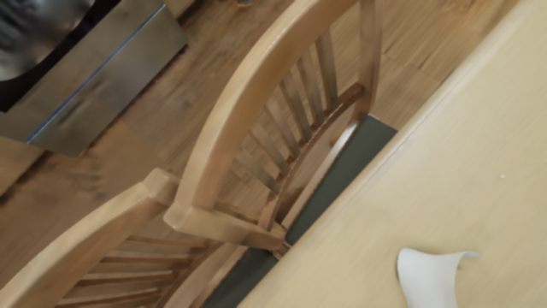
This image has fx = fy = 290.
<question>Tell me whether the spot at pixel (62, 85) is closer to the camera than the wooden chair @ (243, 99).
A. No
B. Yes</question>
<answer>A</answer>
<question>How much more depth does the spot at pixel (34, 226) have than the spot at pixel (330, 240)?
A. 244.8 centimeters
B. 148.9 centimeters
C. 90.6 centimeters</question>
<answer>C</answer>
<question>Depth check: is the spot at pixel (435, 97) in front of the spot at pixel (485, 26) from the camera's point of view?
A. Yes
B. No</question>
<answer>A</answer>
